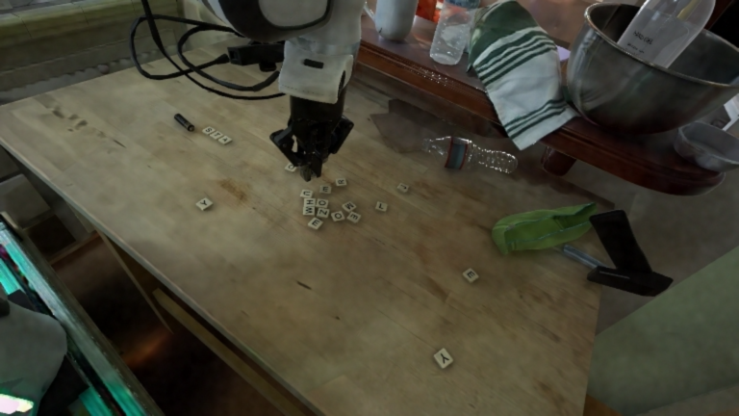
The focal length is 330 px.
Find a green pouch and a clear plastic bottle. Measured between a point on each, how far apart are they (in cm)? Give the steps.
Green pouch: pixel (540, 236), depth ≈ 60.3 cm
Clear plastic bottle: pixel (464, 156), depth ≈ 66.9 cm
Offset in the image plane ≈ 19.5 cm
Depth offset = 66.9 - 60.3 = 6.6 cm
Straight-line distance = √(offset in the image plane² + depth offset²) = √(19.5² + 6.6²) = 20.6 cm
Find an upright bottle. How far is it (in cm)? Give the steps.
Position in the image: (448, 53)
Edges: (437, 24), (468, 34)
Apparent size = √((468 - 437)² + (34 - 24)²) = 33 px
Physical size ≈ 6.1 cm
Distance from the camera = focal length × physical size / apparent size = 330 × 6.1 / 33 = 61.0 cm
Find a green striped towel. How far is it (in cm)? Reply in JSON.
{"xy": [494, 35], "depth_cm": 60.1}
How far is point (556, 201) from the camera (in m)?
0.678
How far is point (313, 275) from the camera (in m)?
0.480
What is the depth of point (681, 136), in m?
0.546
